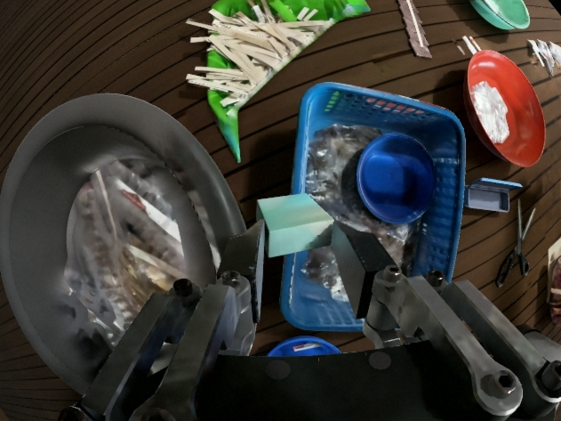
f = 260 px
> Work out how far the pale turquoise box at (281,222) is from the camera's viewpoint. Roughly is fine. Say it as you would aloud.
five inches
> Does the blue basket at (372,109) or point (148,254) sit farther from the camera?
the blue basket at (372,109)
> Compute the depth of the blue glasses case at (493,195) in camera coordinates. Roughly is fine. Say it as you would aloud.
nineteen inches
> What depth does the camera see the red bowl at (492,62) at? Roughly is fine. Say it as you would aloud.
seventeen inches
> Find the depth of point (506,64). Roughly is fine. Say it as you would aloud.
sixteen inches
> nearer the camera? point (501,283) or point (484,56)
point (484,56)
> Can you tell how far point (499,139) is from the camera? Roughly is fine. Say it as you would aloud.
eighteen inches
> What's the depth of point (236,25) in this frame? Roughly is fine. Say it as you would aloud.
seventeen inches
